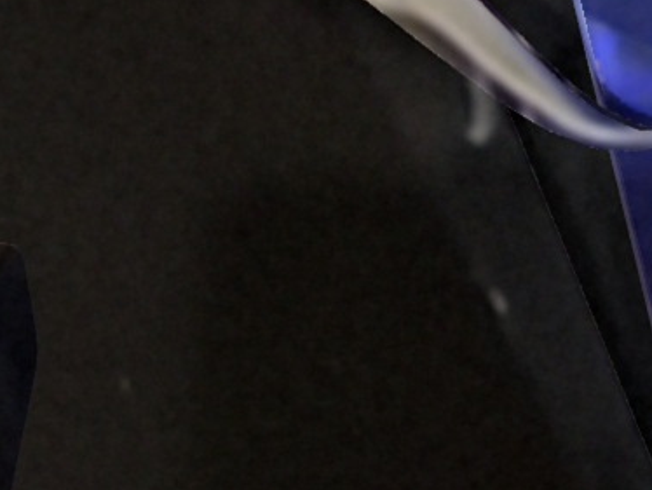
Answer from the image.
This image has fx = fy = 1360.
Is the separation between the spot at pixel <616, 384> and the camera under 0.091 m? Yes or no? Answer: No.
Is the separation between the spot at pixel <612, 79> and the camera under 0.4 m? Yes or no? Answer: Yes.
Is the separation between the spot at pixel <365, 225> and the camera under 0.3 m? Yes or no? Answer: Yes.
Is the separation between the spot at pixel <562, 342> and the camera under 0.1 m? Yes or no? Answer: No.
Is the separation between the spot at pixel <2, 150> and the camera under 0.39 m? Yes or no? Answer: Yes.
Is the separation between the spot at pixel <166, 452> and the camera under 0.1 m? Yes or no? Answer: No.
